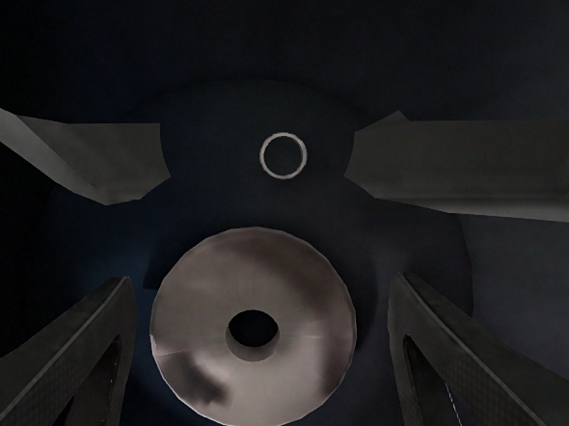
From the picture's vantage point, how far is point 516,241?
0.107 m

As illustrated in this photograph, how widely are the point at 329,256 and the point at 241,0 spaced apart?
0.216 ft

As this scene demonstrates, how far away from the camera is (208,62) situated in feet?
0.341

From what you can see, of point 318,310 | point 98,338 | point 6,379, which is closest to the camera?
point 6,379

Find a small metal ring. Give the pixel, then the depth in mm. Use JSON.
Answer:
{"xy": [303, 149], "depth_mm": 108}

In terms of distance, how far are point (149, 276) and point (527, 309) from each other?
97 millimetres

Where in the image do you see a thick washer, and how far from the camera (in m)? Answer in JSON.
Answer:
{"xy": [300, 316], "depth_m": 0.108}

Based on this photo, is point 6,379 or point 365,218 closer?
point 6,379

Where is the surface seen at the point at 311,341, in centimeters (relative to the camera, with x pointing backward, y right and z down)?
(-10.8, 0.7, 3.3)

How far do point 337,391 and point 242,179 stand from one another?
0.214 feet

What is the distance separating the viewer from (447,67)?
0.094m

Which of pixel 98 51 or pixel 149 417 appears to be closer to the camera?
pixel 98 51

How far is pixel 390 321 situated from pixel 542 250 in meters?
0.039

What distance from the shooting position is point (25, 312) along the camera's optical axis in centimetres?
11.3

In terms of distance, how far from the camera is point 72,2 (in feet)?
0.271

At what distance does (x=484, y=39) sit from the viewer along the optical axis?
0.087 metres

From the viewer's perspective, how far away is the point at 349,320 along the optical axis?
0.108 m

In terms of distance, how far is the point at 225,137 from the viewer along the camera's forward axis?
111 millimetres

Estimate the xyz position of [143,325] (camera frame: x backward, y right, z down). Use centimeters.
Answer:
(-11.5, -3.9, 3.1)
